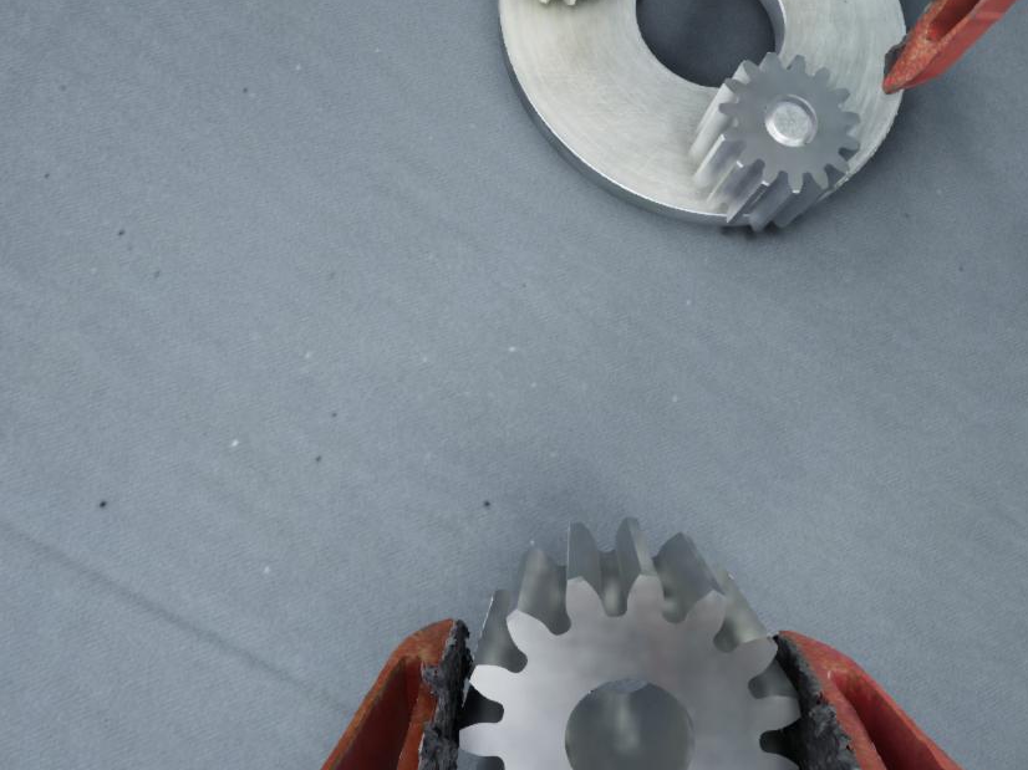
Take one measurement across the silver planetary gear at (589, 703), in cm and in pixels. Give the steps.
True span: about 4.2 cm
Edges: (464, 703), (802, 703)
Apparent span = 802 - 464 = 338 px
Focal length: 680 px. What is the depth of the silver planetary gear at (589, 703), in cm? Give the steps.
Distance = focal length * true span / apparent span = 680 * 4.2 / 338 = 8.4 cm
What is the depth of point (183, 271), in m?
0.190
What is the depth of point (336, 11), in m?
0.210
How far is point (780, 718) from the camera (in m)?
0.081
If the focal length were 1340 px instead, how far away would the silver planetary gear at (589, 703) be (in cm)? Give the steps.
Distance = focal length * true span / apparent span = 1340 * 4.2 / 338 = 16.7 cm
